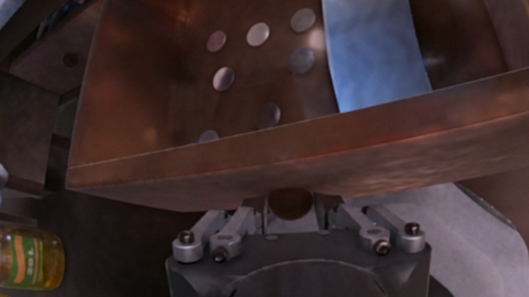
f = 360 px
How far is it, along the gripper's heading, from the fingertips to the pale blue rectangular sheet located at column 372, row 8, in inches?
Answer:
2.0 inches
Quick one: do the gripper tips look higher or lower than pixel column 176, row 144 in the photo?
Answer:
Lower
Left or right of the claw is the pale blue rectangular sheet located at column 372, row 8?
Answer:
Right
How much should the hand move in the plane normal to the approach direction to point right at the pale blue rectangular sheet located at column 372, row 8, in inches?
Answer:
Right by 2.7 inches and up by 5.3 inches
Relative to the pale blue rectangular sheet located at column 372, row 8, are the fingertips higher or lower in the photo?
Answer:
Lower
